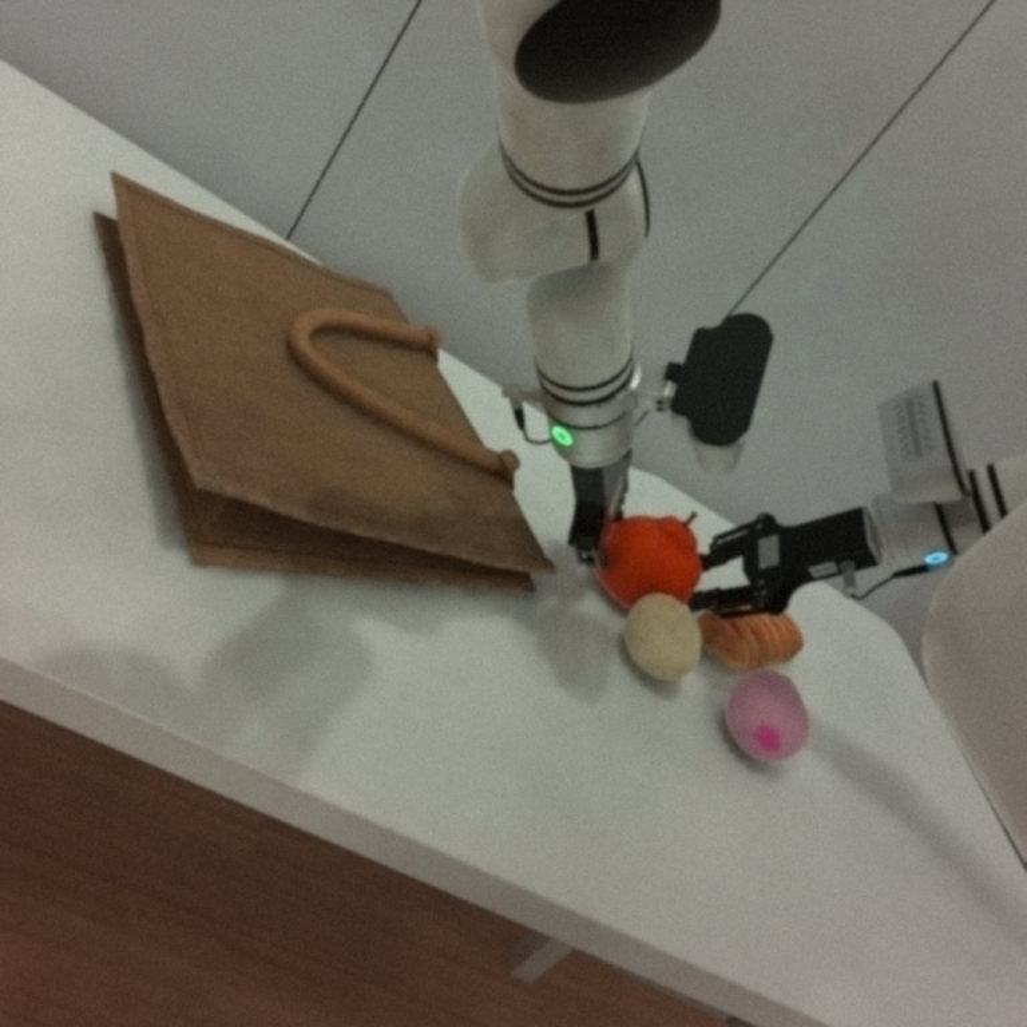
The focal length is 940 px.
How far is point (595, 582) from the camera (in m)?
0.760
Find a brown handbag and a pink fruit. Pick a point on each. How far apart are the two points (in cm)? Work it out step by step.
Brown handbag: pixel (233, 290), depth ≈ 68.9 cm
Pink fruit: pixel (761, 716), depth ≈ 67.5 cm
Gap in the image plane ≈ 49.2 cm
Depth gap = 68.9 − 67.5 = 1.4 cm
Straight-line distance = √(gap in the image plane² + depth gap²) = √(49.2² + 1.4²) = 49.2 cm
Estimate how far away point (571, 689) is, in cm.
62.6
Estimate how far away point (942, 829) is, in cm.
80.5
